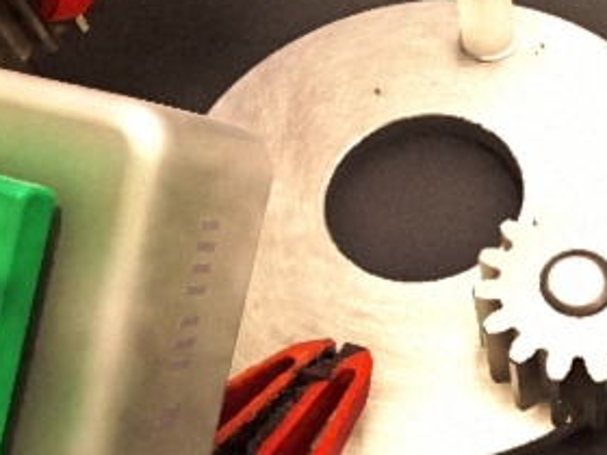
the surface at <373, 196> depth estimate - 24.2 centimeters
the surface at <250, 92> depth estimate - 26.1 centimeters
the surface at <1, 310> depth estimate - 8.2 centimeters
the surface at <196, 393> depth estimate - 9.9 centimeters
